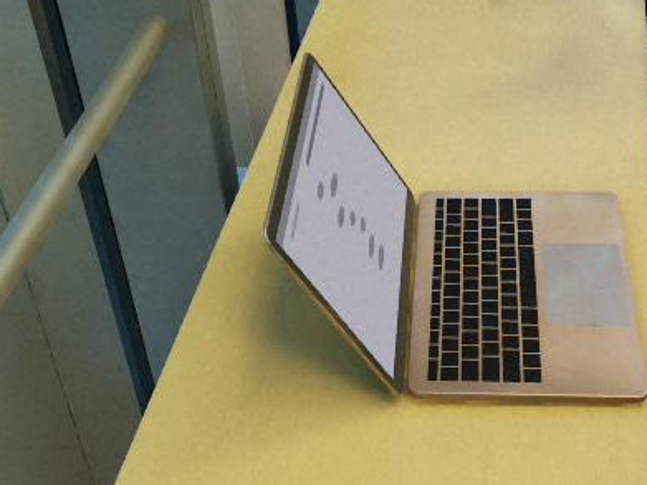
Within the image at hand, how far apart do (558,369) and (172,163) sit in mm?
583

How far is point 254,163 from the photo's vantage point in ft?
4.32

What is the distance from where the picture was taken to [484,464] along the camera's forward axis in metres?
0.94

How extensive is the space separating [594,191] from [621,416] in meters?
0.33

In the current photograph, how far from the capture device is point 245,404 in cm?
101.2

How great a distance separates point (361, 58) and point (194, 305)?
51.1cm

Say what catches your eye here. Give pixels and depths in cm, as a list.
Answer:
- laptop [480, 310]: 106.9 cm

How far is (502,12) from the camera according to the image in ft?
5.14

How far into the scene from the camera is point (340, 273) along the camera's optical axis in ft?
3.21

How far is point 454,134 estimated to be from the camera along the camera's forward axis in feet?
4.37

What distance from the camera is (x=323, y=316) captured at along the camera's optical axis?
109.7 cm

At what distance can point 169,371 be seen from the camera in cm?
105.4

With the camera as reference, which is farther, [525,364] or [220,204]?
[220,204]

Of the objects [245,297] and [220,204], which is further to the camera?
[220,204]

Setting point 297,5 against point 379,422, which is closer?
point 379,422

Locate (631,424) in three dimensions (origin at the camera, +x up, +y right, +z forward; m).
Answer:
(-0.157, 0.266, 0.955)

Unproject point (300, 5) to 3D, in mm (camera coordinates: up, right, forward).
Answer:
(493, -48, 2351)

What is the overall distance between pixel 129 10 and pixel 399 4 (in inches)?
19.25
